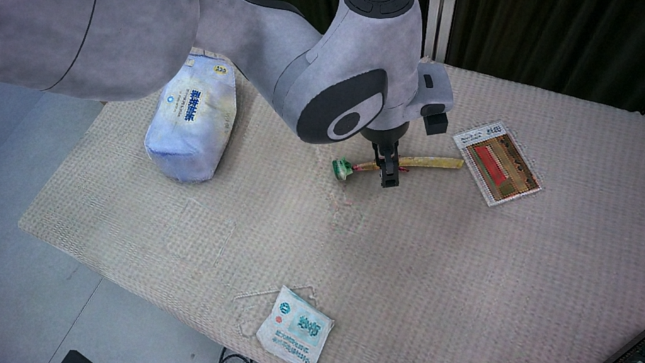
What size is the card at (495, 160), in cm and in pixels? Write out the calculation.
Actual span: about 13.8 cm
Opposite edges: (478, 128), (515, 198)
Span in the image = sqrt((515 - 478)^2 + (198 - 128)^2) = 79 px
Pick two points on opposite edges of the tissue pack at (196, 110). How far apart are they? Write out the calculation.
Actual span: about 24.3 cm
Opposite edges: (172, 178), (216, 57)
Span in the image = sqrt((216 - 172)^2 + (178 - 57)^2) = 129 px
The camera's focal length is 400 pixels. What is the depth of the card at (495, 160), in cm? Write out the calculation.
Depth = focal length * actual span / span in the image = 400 * 13.8 / 79 = 69.9 cm
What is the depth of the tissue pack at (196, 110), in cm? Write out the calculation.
Depth = focal length * actual span / span in the image = 400 * 24.3 / 129 = 75.3 cm
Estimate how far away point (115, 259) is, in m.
0.704
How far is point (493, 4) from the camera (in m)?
0.933
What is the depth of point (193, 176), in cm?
73.1
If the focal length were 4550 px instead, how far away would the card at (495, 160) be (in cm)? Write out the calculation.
Depth = focal length * actual span / span in the image = 4550 * 13.8 / 79 = 794.8 cm
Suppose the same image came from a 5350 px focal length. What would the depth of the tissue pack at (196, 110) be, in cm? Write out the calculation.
Depth = focal length * actual span / span in the image = 5350 * 24.3 / 129 = 1007.8 cm
